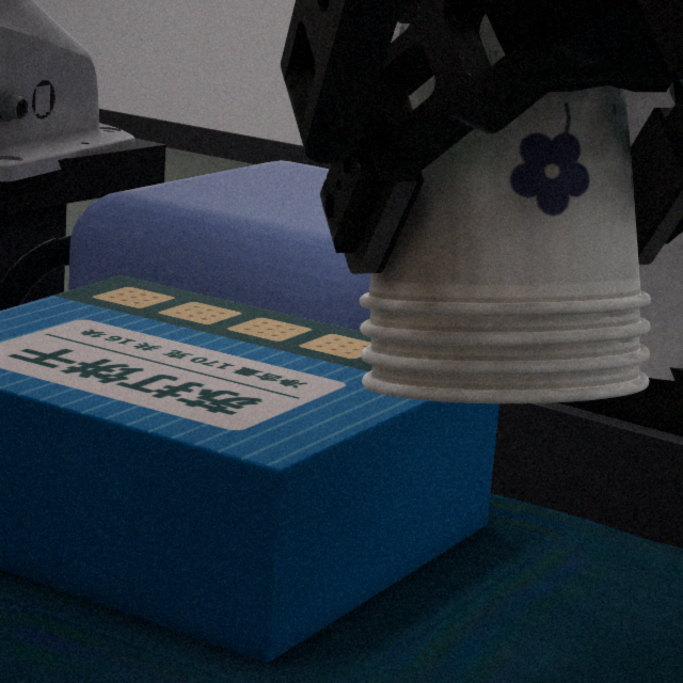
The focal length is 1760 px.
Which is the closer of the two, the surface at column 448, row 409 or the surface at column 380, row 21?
surface at column 380, row 21

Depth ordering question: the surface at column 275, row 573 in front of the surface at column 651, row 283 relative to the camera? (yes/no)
yes

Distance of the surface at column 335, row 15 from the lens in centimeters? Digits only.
34.1

